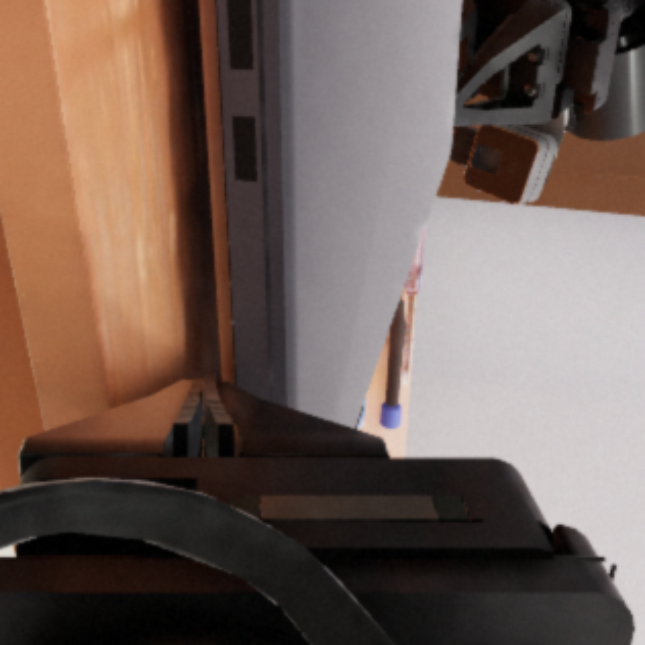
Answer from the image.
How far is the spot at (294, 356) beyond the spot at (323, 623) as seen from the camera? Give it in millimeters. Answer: 106 millimetres
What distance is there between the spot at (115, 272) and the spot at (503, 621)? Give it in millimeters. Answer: 91 millimetres
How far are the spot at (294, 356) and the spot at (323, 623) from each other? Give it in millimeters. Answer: 108 millimetres
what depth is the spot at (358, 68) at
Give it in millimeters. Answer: 228 millimetres
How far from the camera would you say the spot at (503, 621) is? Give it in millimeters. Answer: 113 millimetres
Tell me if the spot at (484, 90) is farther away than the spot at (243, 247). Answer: yes
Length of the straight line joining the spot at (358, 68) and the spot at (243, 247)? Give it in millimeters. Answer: 66 millimetres
